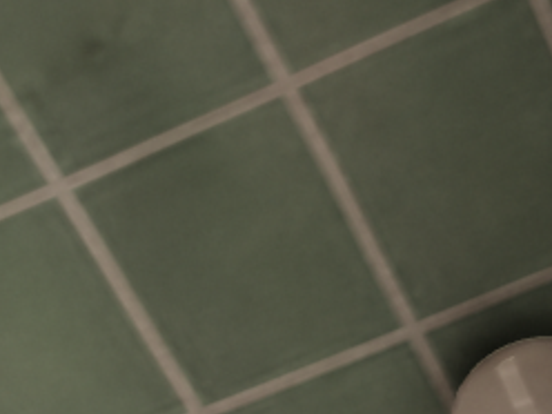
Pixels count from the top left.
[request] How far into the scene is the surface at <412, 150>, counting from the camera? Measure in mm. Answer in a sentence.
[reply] That's 210 mm.
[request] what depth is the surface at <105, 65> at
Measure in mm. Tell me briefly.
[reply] Roughly 204 mm.
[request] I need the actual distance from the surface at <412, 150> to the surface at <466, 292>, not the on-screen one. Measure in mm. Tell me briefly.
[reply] Just about 26 mm.
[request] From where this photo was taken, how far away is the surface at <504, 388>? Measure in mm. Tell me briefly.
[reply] Approximately 217 mm.
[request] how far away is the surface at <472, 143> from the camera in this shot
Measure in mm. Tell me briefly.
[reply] 210 mm or so.
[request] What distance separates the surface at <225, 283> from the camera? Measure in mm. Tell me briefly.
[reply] Around 221 mm.
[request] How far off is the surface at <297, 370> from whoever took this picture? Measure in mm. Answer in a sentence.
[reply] I'd say 228 mm.
